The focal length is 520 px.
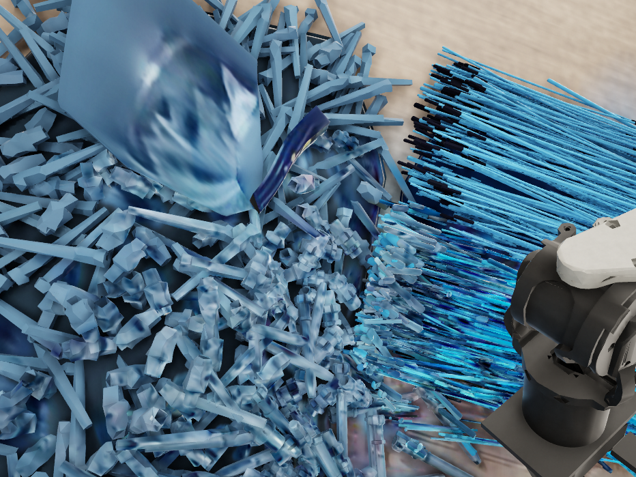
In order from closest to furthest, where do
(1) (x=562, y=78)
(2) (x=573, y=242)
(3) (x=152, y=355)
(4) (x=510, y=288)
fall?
(2) (x=573, y=242) < (3) (x=152, y=355) < (4) (x=510, y=288) < (1) (x=562, y=78)

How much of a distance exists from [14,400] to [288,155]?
0.33 m

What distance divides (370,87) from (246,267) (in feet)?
0.90

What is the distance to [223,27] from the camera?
60.4 centimetres

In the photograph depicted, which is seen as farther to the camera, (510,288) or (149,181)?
(510,288)

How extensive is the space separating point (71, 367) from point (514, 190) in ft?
1.62

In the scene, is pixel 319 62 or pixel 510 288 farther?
pixel 319 62

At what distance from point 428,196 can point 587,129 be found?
238 mm

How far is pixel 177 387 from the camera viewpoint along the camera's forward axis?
1.450ft

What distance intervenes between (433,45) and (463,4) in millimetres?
93

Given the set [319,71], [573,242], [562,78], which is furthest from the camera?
[562,78]

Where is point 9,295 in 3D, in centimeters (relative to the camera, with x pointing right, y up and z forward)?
(-27.4, -5.0, 46.4)

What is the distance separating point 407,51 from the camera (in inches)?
27.30

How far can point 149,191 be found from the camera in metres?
0.50

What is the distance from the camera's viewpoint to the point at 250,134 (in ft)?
1.81

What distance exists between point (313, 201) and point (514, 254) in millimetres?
222

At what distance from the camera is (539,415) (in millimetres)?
365

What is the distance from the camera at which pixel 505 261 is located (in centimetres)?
57.5

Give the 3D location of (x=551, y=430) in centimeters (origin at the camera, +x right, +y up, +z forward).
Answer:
(16.3, -13.4, 36.5)

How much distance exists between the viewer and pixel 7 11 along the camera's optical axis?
0.54 meters

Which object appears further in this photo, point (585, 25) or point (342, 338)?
point (585, 25)

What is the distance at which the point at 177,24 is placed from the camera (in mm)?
559

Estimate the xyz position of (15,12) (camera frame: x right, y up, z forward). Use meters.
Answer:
(-0.345, 0.257, 0.595)
